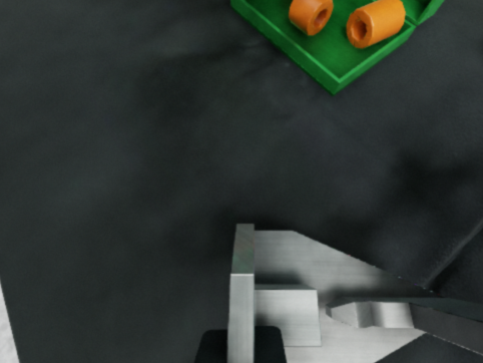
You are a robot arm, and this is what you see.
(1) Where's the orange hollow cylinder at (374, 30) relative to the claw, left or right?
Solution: right
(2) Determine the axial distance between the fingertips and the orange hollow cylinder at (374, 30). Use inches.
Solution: 3.9
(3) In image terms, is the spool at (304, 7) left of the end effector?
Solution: no
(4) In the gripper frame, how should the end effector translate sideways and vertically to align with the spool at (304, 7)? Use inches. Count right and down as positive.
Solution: 1.7, -7.6
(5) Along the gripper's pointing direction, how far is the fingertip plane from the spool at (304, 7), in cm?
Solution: 10.5
